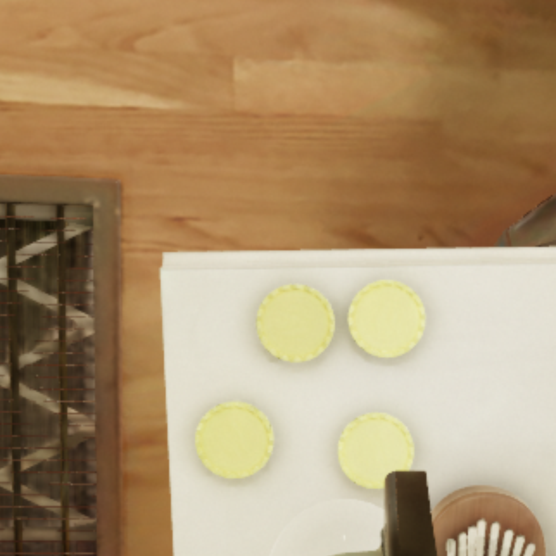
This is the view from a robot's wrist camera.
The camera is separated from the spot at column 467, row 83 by 0.985 m.
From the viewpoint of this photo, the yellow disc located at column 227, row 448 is 0.372 m away.
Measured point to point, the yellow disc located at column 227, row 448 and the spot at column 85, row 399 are 0.713 m apart.
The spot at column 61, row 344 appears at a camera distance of 1.017 m.
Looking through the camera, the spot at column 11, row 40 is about 1.019 m away.
